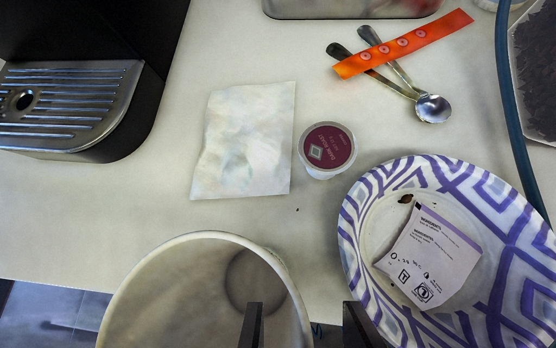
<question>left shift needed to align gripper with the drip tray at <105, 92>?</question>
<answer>Yes</answer>
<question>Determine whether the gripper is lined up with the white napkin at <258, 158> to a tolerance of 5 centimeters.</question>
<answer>No</answer>
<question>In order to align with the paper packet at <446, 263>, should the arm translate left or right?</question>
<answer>right</answer>
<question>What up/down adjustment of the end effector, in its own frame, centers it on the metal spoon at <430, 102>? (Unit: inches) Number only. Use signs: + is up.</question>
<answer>5.3</answer>
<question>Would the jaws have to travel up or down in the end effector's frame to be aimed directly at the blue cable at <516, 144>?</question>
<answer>up</answer>
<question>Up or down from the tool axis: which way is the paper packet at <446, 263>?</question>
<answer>down</answer>
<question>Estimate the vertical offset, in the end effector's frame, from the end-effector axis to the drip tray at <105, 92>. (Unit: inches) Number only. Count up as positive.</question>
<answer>5.8</answer>
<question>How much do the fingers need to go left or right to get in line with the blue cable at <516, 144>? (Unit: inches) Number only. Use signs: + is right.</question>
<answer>7.9</answer>
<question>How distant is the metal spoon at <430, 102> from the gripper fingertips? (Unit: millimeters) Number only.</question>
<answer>238</answer>
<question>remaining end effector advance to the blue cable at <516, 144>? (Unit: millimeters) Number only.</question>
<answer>88</answer>
